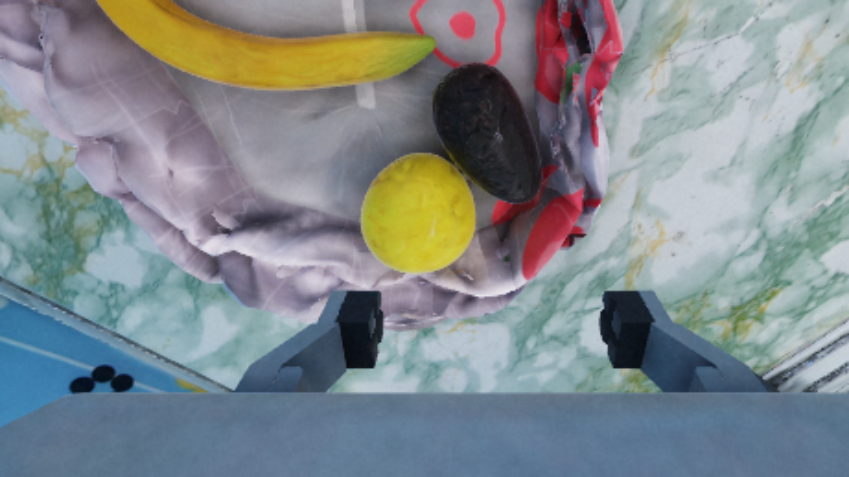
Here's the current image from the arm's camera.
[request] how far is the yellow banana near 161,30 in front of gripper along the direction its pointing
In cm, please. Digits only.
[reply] 13.1
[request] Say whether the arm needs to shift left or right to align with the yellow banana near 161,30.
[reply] left
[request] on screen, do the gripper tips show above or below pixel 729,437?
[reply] above
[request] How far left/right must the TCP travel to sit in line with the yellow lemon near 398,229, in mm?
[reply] 47 left
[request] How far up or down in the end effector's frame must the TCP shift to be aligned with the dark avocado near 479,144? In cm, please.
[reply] 1.9 up
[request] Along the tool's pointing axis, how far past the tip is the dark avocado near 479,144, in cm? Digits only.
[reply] 10.5
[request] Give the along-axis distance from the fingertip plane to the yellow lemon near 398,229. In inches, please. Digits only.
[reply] 3.8
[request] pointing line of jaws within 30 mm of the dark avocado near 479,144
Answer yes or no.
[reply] yes
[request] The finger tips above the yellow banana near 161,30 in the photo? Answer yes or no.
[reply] no
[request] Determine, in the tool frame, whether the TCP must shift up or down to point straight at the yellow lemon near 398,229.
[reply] down
